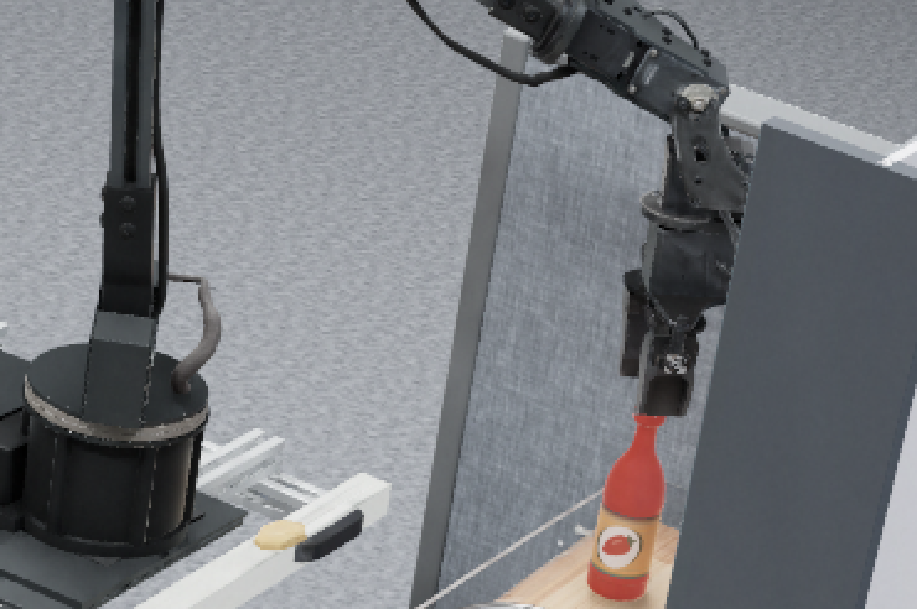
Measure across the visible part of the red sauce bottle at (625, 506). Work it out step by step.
Actual size ≈ 3.2 cm
Endpoints: (602, 502), (661, 512)
Size in pixels = √((661 − 602)² + (512 − 502)²) = 60 px
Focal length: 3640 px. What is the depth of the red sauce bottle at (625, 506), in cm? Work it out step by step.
Depth = focal length × actual size ÷ size in pixels = 3640 × 3.2 ÷ 60 = 194.1 cm
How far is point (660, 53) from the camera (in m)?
1.82
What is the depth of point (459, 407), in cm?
215.2
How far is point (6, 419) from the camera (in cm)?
191.7
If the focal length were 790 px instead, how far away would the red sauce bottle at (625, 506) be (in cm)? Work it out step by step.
Depth = focal length × actual size ÷ size in pixels = 790 × 3.2 ÷ 60 = 42.1 cm
